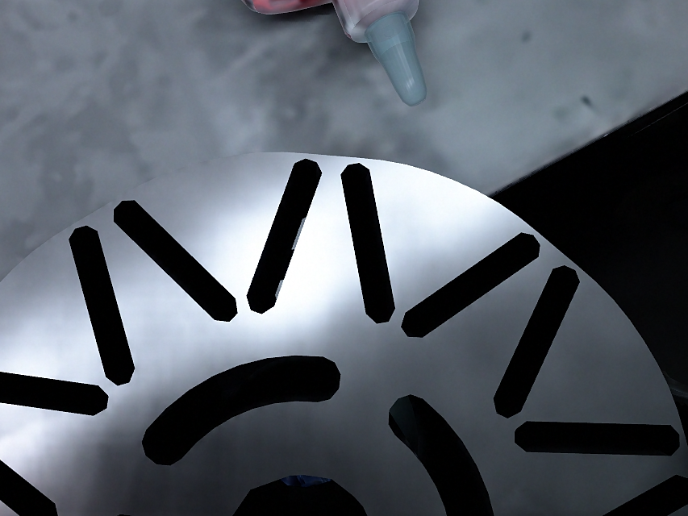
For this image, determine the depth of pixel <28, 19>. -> 22.8 centimetres from the camera.
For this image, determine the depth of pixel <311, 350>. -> 5.3 centimetres from the camera.
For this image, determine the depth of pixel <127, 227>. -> 5.6 centimetres from the camera.
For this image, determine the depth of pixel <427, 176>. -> 5.5 centimetres from the camera.
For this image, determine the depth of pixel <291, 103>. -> 22.4 centimetres from the camera.
